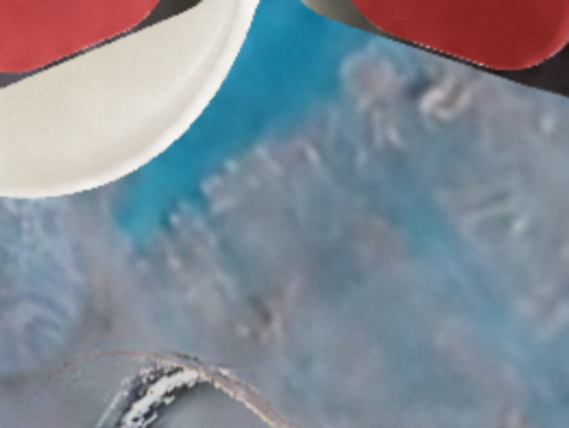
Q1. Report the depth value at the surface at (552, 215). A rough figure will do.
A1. 24 centimeters

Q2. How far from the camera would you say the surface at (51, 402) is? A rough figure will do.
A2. 33 centimeters

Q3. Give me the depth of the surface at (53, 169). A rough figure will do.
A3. 16 centimeters

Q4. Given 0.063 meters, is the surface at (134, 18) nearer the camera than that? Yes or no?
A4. No

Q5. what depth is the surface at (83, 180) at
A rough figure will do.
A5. 15 centimeters

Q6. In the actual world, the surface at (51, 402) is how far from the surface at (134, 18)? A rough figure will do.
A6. 22 centimeters

